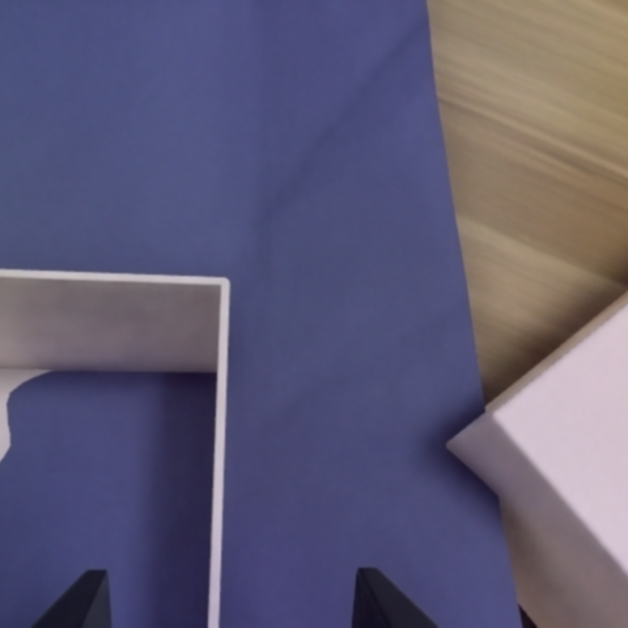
**Question:** Does point (577, 30) lie left or right of the jaws?
**Answer:** right

**Question:** Distance, please: fingertips to point (124, 291).
**Answer:** roughly 72 millimetres

**Question:** Point (577, 30): how far in front of the fingers, along the direction the hand points?
**Answer:** roughly 207 millimetres

